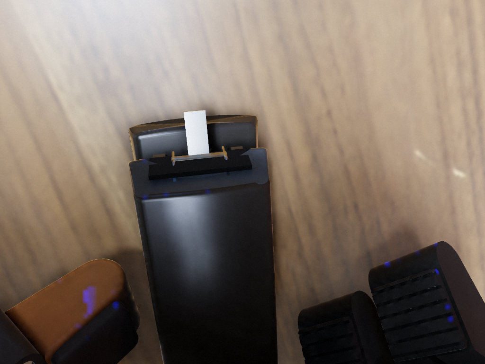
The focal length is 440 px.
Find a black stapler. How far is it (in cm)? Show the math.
Position in the image: (215, 191)
Endpoints: (141, 242), (272, 234)
Span in the image = √((272 - 141)² + (242 - 234)²) = 131 px
Actual span ≈ 3.1 cm
Distance from the camera = focal length · actual span / span in the image = 440 · 3.1 / 131 = 10.4 cm
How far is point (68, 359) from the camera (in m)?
0.106
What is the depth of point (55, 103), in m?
0.125
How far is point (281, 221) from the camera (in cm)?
15.2
